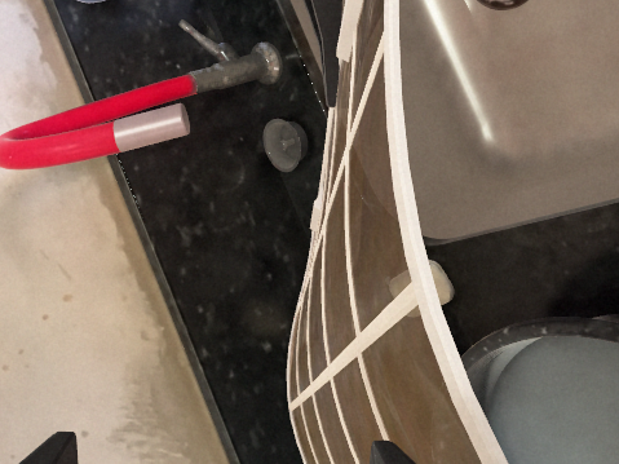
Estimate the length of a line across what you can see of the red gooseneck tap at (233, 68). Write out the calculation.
Physical size ~ 4.3 cm
Edges: (231, 46), (236, 85)
Apparent size = sqrt((236 - 231)**2 + (85 - 46)**2) = 39 px
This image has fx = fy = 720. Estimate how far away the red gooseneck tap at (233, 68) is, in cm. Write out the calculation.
Depth = focal length * physical size / apparent size = 720 * 4.3 / 39 = 79.4 cm
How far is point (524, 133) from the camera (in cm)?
82.2
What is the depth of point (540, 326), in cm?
52.6
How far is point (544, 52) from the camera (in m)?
0.785
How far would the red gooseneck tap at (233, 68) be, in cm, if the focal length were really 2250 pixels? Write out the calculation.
Depth = focal length * physical size / apparent size = 2250 * 4.3 / 39 = 248.1 cm
